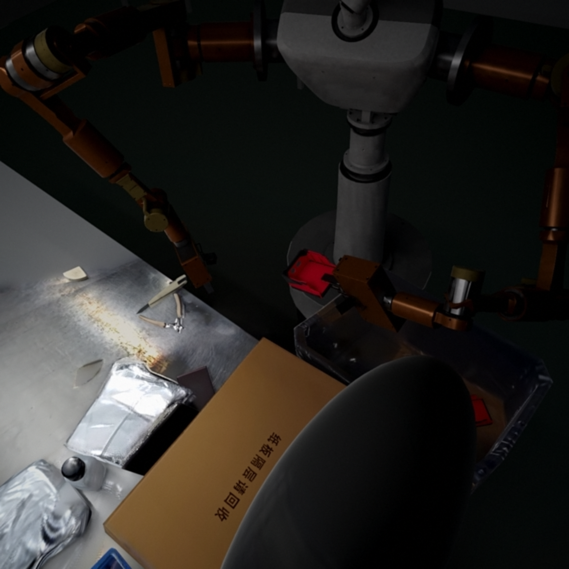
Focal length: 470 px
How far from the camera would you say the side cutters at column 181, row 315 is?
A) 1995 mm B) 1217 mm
B
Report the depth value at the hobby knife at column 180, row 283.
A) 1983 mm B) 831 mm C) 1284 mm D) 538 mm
C
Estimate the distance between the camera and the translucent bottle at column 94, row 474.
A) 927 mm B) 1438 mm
A
